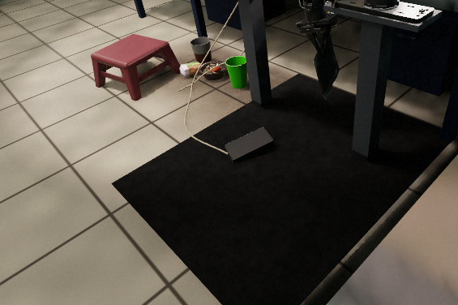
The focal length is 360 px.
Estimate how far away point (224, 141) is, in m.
1.113
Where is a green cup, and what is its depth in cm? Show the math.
Location: (237, 77)
Edge pixels: (234, 55), (241, 88)
Span in the image = sqrt((241 - 234)**2 + (88 - 55)**2) = 34 px
True span ~ 12.3 cm
Distance = focal length * true span / span in the image = 360 * 12.3 / 34 = 130.2 cm
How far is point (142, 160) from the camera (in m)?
1.082
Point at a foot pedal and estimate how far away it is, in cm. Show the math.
Location: (258, 141)
Edge pixels: (229, 155), (270, 136)
Span in the image = sqrt((270 - 229)**2 + (155 - 136)**2) = 45 px
True span ~ 13.3 cm
Distance = focal length * true span / span in the image = 360 * 13.3 / 45 = 106.4 cm
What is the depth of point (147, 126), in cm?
121.8
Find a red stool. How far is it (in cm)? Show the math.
Location: (102, 62)
Edge pixels: (95, 86), (171, 48)
Span in the image = sqrt((171 - 95)**2 + (86 - 48)**2) = 85 px
True span ~ 34.9 cm
Distance = focal length * true span / span in the image = 360 * 34.9 / 85 = 147.8 cm
